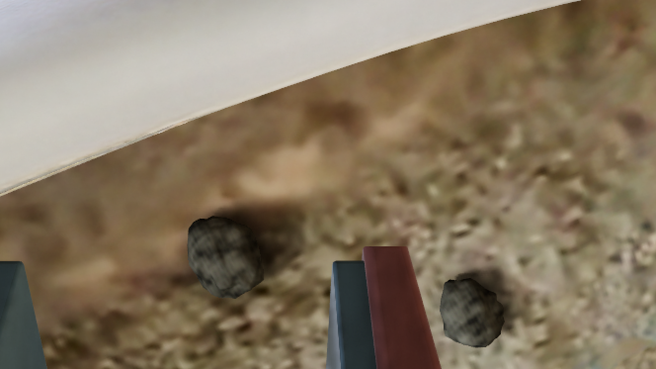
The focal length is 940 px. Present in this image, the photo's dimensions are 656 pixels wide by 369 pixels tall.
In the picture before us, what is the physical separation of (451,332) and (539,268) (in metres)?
0.033

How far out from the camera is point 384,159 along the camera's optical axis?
276 mm

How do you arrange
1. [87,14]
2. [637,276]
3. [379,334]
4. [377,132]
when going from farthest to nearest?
[637,276]
[377,132]
[87,14]
[379,334]

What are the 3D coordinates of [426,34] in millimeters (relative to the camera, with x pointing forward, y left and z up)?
(145, -15, 23)

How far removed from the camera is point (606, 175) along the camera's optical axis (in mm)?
286

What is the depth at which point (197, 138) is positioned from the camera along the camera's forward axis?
26.1cm

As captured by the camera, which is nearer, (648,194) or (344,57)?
(344,57)

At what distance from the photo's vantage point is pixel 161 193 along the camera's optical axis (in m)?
0.266

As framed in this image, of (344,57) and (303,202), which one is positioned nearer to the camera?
(344,57)

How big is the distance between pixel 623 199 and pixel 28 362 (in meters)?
0.230

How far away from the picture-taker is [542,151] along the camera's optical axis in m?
0.283

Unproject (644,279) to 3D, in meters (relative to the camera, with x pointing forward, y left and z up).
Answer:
(0.296, -0.097, -0.029)

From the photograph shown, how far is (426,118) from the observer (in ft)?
0.899

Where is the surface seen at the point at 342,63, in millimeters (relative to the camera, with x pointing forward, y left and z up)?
(145, -2, 19)

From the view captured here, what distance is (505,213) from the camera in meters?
0.285

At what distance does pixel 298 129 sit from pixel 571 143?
8.2cm

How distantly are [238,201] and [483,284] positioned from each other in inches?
3.08

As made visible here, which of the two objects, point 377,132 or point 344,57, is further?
point 377,132

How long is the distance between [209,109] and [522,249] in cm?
16.5

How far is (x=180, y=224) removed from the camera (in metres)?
0.271

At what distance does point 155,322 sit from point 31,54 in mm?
153

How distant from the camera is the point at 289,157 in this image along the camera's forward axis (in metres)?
0.271

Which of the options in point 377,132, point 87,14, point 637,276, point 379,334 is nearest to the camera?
point 379,334
